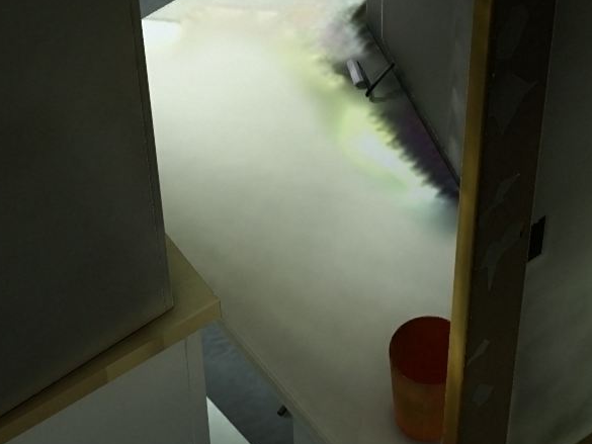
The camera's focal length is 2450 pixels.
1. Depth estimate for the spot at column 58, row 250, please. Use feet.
6.7
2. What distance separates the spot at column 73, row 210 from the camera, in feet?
6.6
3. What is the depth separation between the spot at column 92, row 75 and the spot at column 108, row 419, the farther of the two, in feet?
1.4
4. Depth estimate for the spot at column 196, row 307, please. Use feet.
7.4
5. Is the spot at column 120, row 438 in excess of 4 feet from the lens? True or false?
true
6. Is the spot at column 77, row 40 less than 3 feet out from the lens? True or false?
false
